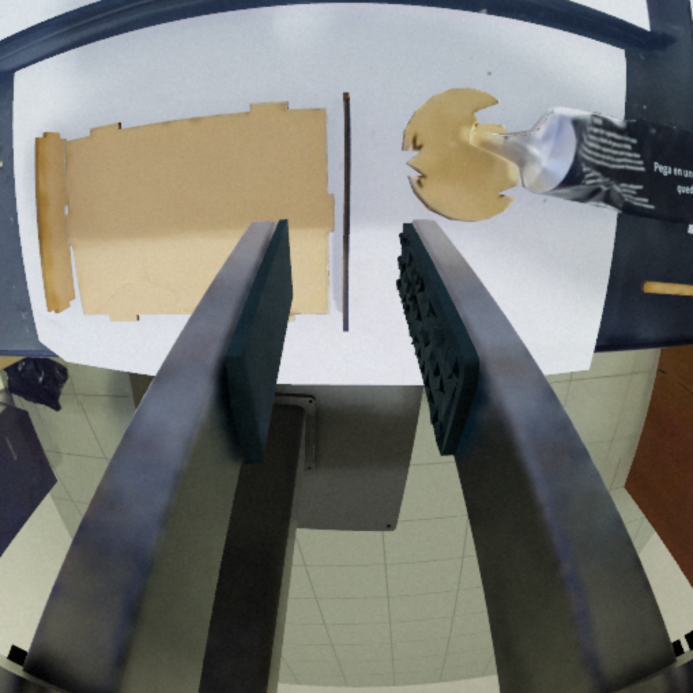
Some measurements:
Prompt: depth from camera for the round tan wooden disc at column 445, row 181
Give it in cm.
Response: ~14.7 cm

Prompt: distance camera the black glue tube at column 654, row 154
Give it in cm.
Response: ~13.6 cm

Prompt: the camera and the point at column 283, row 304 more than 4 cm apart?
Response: Yes

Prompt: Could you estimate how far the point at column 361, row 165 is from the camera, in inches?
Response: ~5.8 in

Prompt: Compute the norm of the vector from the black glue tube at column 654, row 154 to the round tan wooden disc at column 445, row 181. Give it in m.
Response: ~0.110 m

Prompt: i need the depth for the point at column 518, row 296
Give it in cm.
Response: ~16.9 cm

